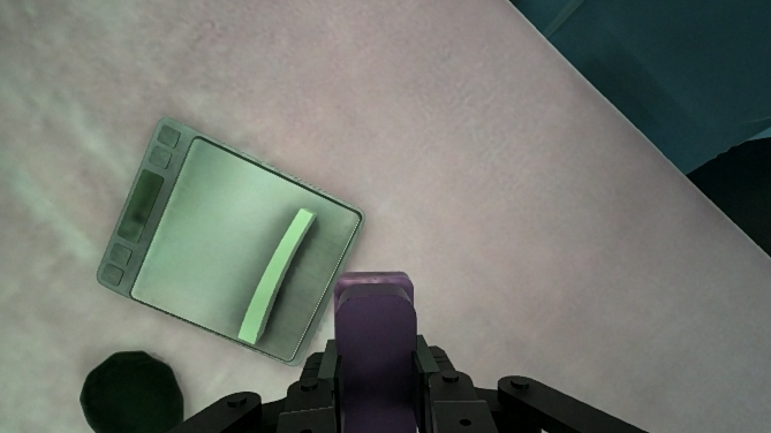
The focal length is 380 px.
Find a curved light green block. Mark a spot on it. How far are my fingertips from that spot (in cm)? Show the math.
Where the fingertips would meet: pixel (376, 367), depth ≈ 14.8 cm
Curved light green block: pixel (274, 275), depth ≈ 20.0 cm
Ahead = object depth - fingertip depth = 20.0 - 14.8 = 5.2 cm
Right of the fingertips ≈ -5.4 cm
Down from the fingertips ≈ -3.1 cm
Distance = √(ahead² + right² + down²) = √(5.2² + (-5.4)² + (-3.1)²) = 8.1 cm
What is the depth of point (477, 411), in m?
0.084
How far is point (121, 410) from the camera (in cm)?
19.8
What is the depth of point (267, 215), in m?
0.215
